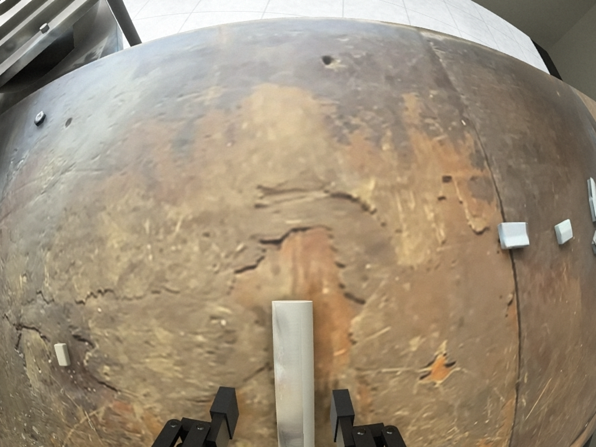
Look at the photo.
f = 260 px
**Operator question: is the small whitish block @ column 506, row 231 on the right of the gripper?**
yes

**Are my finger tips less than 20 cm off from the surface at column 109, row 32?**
no

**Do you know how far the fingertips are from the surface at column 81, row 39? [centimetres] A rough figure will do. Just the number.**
41

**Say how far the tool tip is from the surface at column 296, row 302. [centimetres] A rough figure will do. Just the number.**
5

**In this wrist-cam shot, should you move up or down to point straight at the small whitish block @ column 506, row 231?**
up

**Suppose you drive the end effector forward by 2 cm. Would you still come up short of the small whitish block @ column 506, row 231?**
yes

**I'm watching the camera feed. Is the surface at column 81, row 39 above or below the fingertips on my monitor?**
above

